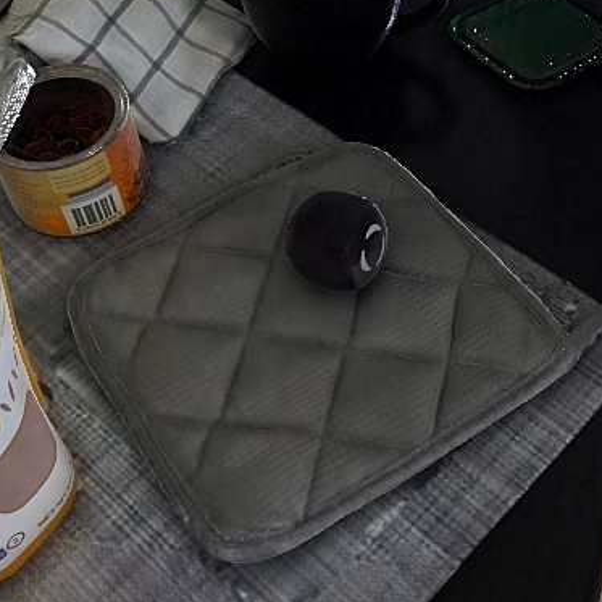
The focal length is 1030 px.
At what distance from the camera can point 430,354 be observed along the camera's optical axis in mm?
531

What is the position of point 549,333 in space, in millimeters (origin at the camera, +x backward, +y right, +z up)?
(-531, 129, -17)

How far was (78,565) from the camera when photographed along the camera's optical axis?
1.622ft

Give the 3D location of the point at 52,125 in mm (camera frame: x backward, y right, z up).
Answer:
(-621, -149, 106)

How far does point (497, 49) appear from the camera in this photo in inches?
26.24

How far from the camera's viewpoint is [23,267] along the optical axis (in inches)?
23.74

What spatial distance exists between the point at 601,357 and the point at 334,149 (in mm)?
205

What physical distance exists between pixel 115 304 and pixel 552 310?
0.24 meters

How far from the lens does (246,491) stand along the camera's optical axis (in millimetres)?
495

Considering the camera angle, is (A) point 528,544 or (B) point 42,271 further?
(B) point 42,271

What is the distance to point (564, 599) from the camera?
463 mm

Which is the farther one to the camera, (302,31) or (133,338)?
(302,31)

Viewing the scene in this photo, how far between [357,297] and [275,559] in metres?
0.14

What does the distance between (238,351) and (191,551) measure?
4.13 inches

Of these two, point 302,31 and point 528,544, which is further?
point 302,31

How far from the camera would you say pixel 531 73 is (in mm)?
650

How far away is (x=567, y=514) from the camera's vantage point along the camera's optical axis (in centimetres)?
48.5

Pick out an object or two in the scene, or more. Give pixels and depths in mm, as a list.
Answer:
- green rounded rectangular slab (520,25): 682 mm
- grey quilted pot holder (247,420): 518 mm
- can (94,200): 591 mm
